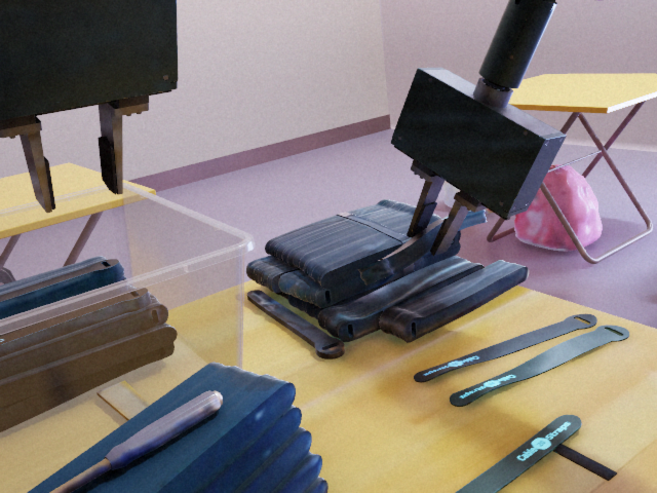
### which is nearer, point <377, 259> or the small screwdriver located at <142, 448>
the small screwdriver located at <142, 448>

### Find the depth of point <98, 282>. Answer in centimeters.
66.6 cm

### Give me the direct distance from the small screwdriver located at <142, 448> to point <87, 13>. Answer in centimeters.
27.3 cm

### At what distance from the camera does point <317, 272> appear? Answer in centimeters.
70.0 cm

### Give me the direct distance from point <377, 259> to point <7, 17>. Answer in centimeters.
43.5 cm

### depth check: point <306, 484> vs point <636, 292>, which is farther
point <636, 292>

